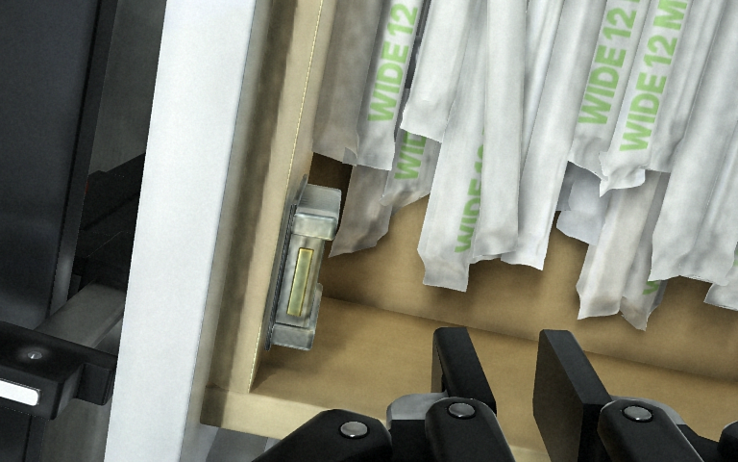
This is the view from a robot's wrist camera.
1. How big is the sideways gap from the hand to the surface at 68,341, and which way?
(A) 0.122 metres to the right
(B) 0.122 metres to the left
B
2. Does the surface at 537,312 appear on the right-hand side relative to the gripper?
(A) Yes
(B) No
A
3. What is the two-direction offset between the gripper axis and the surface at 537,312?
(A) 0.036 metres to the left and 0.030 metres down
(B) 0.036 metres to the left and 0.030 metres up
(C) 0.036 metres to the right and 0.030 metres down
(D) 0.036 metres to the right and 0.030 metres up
C
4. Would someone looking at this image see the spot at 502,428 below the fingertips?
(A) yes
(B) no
A
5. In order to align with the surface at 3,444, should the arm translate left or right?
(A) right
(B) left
B
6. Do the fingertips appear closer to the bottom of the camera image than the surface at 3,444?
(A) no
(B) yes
A
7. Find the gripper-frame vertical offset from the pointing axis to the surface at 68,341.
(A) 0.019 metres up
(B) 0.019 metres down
B
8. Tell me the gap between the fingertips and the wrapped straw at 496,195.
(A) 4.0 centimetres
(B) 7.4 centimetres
B
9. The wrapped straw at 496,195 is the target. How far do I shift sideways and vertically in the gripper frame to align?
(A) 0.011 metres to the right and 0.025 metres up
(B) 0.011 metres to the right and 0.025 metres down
A
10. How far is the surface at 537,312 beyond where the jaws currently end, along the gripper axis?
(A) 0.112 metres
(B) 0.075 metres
A
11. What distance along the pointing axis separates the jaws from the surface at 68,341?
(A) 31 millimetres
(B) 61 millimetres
B
